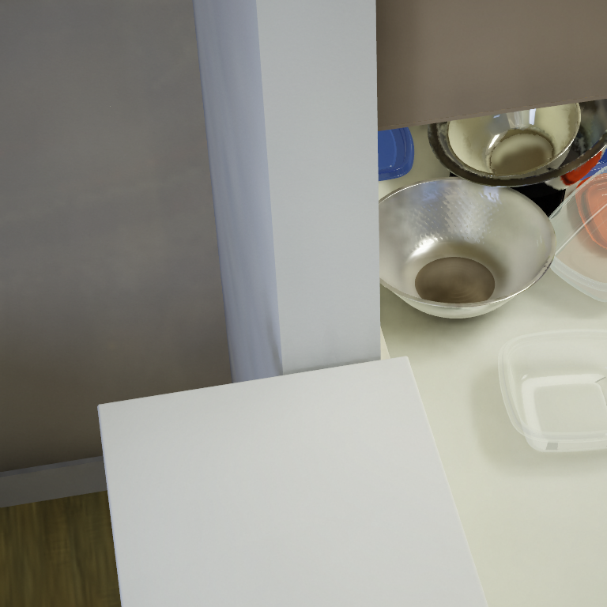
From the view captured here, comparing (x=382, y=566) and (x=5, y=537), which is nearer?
(x=382, y=566)

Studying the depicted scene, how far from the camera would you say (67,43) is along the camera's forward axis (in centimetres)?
250.8

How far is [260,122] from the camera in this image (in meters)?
1.693

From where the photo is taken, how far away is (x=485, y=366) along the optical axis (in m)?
2.109

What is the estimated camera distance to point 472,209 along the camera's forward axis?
7.428 feet

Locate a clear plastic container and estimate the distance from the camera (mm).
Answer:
(574,360), 2090 mm

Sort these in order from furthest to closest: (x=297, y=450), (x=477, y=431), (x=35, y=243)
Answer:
1. (x=35, y=243)
2. (x=477, y=431)
3. (x=297, y=450)

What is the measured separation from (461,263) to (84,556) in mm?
1158

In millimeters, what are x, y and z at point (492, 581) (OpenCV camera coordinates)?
(215, 315, 1860)

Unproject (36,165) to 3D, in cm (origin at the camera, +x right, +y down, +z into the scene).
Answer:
(-43.1, -22.3, 265.2)

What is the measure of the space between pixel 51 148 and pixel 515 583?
1159 mm

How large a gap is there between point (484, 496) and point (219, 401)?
0.347 metres

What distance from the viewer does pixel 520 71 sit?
1700mm

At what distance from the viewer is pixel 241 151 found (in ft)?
6.553

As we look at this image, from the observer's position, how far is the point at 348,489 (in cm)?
174.8

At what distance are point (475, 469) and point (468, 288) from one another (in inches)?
12.54

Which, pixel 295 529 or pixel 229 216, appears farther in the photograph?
pixel 229 216

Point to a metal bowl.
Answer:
(457, 275)

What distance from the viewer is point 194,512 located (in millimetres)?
1734
